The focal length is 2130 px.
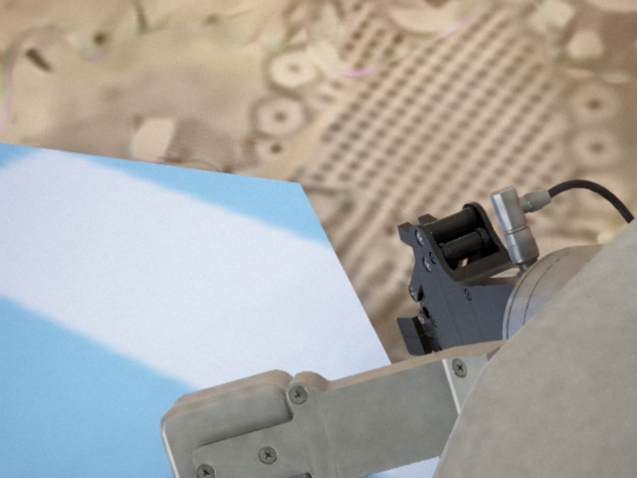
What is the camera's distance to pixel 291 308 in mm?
813

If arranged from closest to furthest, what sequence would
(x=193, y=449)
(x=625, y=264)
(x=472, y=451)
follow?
(x=472, y=451) → (x=625, y=264) → (x=193, y=449)

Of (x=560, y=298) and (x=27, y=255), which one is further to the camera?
(x=27, y=255)

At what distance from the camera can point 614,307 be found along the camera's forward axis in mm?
511

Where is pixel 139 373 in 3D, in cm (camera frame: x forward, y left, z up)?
(80.2, 6.7, -5.1)

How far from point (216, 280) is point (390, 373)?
0.628 feet

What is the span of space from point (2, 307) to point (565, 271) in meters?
0.26

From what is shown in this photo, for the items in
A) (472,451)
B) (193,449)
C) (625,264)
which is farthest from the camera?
(193,449)

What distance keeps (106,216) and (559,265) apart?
0.23m

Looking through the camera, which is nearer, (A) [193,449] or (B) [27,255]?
(A) [193,449]

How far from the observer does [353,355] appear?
0.80 m

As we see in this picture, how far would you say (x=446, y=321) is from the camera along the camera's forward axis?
0.77 meters

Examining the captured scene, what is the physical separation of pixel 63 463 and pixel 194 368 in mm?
61

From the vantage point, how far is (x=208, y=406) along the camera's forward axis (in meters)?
0.65

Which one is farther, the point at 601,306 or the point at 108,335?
the point at 108,335

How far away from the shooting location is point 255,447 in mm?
649

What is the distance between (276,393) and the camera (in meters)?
0.65

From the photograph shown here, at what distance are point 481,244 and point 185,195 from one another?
13.6 cm

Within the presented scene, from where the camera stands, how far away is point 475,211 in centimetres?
76.7

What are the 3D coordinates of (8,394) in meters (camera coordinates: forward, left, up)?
(0.799, 0.117, -0.059)

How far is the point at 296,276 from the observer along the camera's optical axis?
2.692 ft

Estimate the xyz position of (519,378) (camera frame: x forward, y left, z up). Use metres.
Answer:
(0.496, -0.047, -0.033)

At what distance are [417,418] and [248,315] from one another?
0.596 feet
